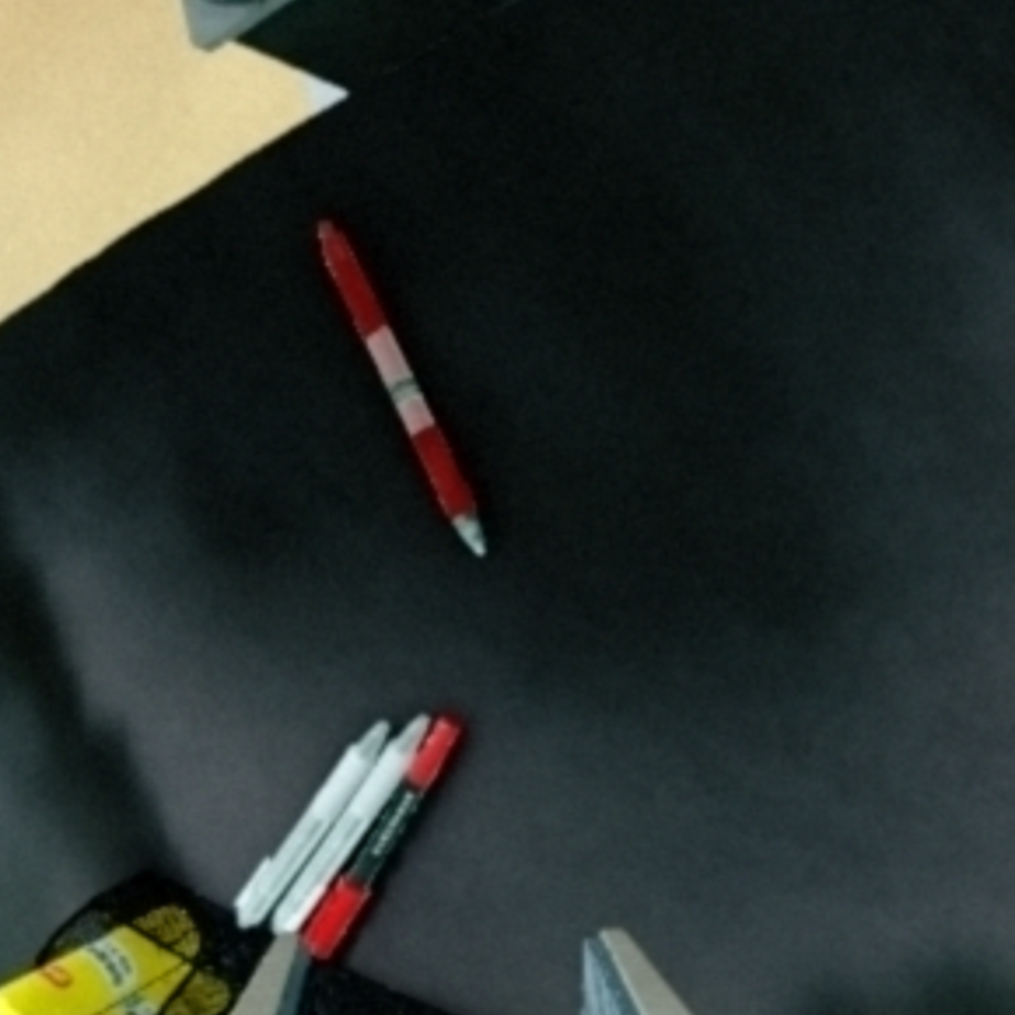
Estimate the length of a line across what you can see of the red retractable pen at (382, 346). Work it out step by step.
True size ≈ 14.4 cm
Endpoints: (322, 224), (482, 551)
Size in pixels = √((482 − 322)² + (551 − 224)²) = 364 px
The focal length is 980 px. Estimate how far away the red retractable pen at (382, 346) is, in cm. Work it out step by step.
Depth = focal length × true size ÷ size in pixels = 980 × 14.4 ÷ 364 = 38.8 cm
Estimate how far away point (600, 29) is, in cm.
33.1
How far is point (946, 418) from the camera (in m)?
0.276
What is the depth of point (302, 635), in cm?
40.7
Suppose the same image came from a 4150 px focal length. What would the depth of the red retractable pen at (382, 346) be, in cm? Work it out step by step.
Depth = focal length × true size ÷ size in pixels = 4150 × 14.4 ÷ 364 = 164.2 cm
